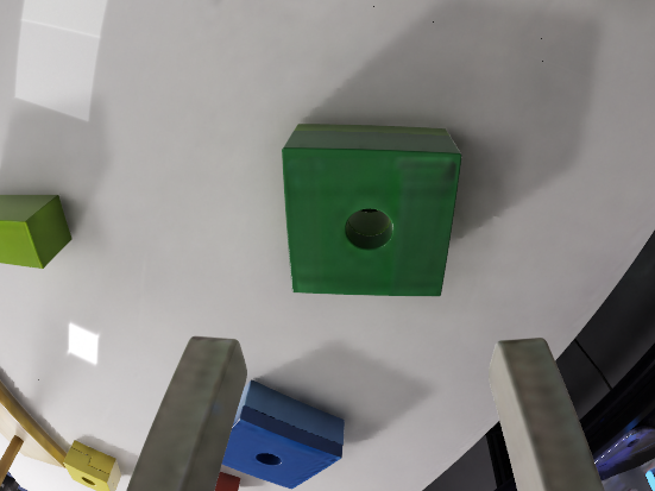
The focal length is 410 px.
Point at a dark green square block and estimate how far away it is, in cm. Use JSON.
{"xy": [327, 197], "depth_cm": 13.9}
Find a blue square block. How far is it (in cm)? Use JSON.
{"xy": [298, 454], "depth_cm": 22.3}
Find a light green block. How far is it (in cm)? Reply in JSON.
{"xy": [35, 219], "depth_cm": 15.1}
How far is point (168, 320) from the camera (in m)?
0.209
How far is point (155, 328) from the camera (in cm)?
21.3
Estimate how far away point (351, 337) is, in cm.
21.3
